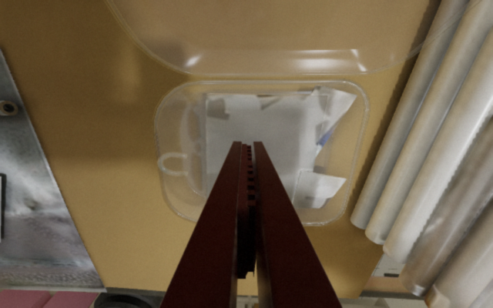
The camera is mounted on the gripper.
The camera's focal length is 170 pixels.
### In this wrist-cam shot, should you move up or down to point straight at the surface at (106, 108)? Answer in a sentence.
Going by the hand-eye camera, the hand must shift toward the surface at (106, 108) up.

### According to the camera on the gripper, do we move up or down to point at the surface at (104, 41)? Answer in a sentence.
From the wrist cam's viewpoint, getting the tool on the surface at (104, 41) means going up.

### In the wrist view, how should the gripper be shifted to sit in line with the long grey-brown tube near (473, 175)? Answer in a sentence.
Lining the jaws up with the long grey-brown tube near (473, 175) requires a translation of 116 mm right and 10 mm down.

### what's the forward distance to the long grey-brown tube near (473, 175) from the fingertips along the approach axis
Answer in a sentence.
The forward offset of the long grey-brown tube near (473, 175) from the gripper's fingertips along the approach axis is 8 mm.

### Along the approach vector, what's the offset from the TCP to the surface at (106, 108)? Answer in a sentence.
Only counting the approach direction, the surface at (106, 108) is forward of the fingertip plane by 58 mm.

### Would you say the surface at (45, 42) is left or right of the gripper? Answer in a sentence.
With the gripper as reference, the surface at (45, 42) sits to the left.

